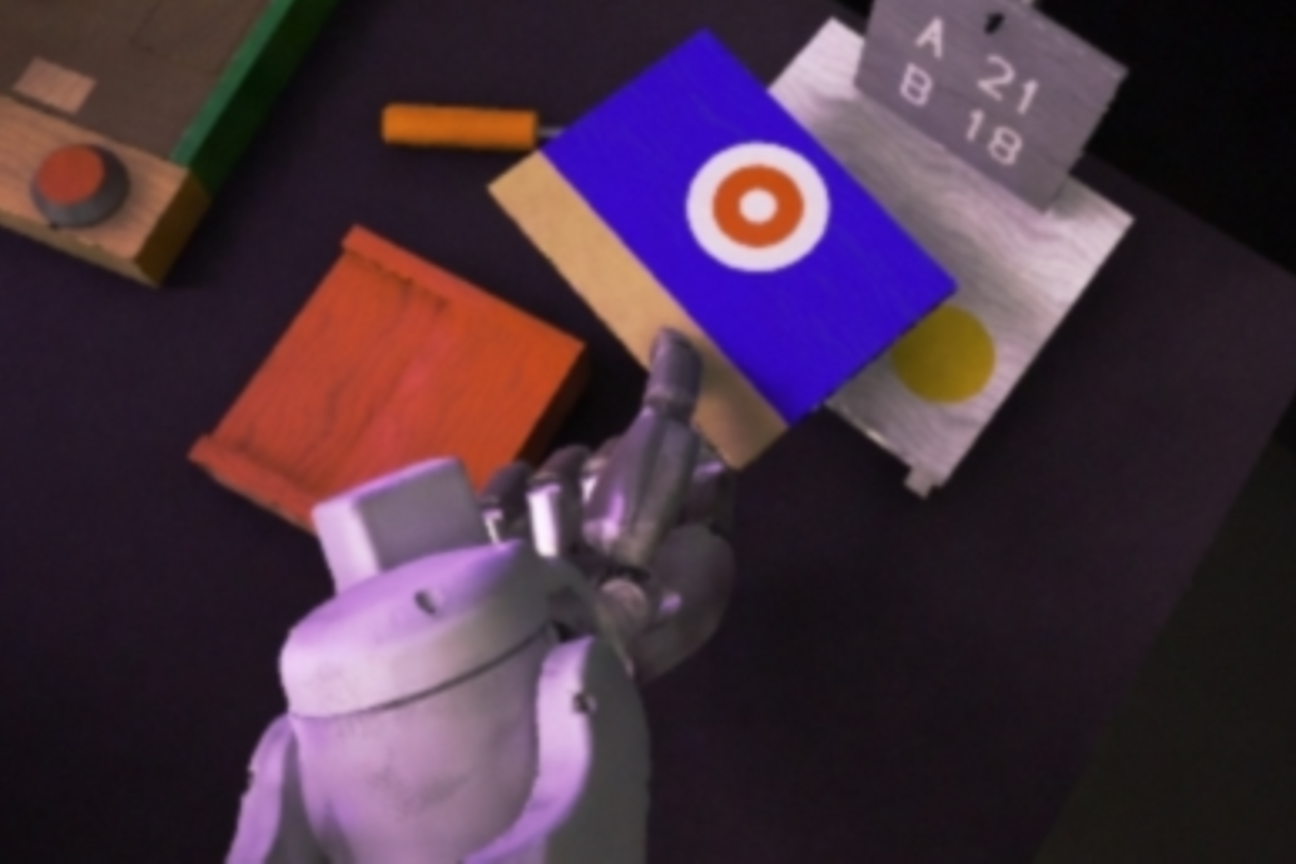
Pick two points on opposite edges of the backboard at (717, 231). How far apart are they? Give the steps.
Real size ≈ 17.1 cm
Opposite edges: (603, 101), (849, 381)
Size in pixels = √((849 - 603)² + (381 - 101)²) = 373 px
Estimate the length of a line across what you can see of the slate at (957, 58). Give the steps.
Real size ≈ 11.6 cm
Opposite edges: (874, 5), (1088, 143)
Size in pixels = √((1088 - 874)² + (143 - 5)²) = 255 px
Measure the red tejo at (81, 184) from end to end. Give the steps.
Real size ≈ 4.4 cm
Opposite edges: (47, 219), (113, 152)
Size in pixels = √((113 - 47)² + (219 - 152)²) = 94 px
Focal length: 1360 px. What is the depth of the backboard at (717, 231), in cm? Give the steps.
Depth = focal length × real size / size in pixels = 1360 × 17.1 / 373 = 62.3 cm
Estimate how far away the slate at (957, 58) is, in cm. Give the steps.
Depth = focal length × real size / size in pixels = 1360 × 11.6 / 255 = 61.9 cm
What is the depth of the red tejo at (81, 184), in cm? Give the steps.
Depth = focal length × real size / size in pixels = 1360 × 4.4 / 94 = 63.7 cm
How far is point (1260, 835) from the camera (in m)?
1.339
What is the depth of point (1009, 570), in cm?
66.4
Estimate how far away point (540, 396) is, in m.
0.633
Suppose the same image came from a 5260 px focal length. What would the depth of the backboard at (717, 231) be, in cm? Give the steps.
Depth = focal length × real size / size in pixels = 5260 × 17.1 / 373 = 241.1 cm
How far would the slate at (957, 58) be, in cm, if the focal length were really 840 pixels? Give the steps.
Depth = focal length × real size / size in pixels = 840 × 11.6 / 255 = 38.2 cm
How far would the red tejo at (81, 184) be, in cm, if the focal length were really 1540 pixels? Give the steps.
Depth = focal length × real size / size in pixels = 1540 × 4.4 / 94 = 72.1 cm
